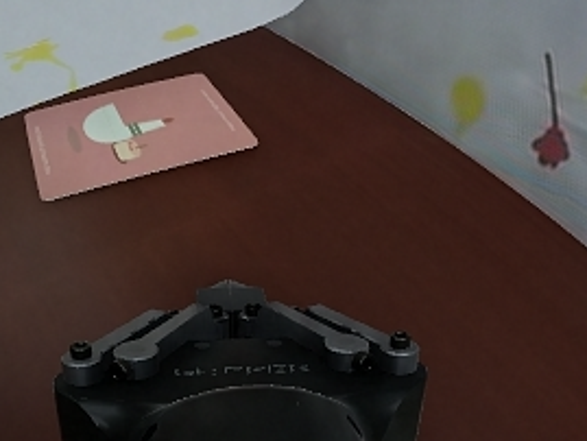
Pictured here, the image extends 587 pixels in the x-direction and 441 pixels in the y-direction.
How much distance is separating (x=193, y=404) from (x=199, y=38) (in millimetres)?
308

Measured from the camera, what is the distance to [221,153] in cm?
30.0

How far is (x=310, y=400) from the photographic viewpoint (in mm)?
91

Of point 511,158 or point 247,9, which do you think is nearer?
point 511,158

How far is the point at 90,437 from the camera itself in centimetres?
10.2

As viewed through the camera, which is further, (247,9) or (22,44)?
(247,9)

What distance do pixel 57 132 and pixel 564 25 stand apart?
308 millimetres

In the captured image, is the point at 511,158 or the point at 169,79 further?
the point at 169,79

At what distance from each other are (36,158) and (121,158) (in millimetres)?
54

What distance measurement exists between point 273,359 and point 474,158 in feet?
0.851

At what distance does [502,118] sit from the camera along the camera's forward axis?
298 mm

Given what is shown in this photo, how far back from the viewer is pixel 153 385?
0.113 meters

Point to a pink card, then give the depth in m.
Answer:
[193, 110], 0.330 m

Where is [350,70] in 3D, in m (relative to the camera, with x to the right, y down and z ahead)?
(0.047, -0.116, 0.394)

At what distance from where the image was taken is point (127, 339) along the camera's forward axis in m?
0.126

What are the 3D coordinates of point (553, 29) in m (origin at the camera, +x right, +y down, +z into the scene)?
(0.146, -0.101, 0.247)

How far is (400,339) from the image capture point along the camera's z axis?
0.399ft

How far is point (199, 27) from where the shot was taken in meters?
0.355
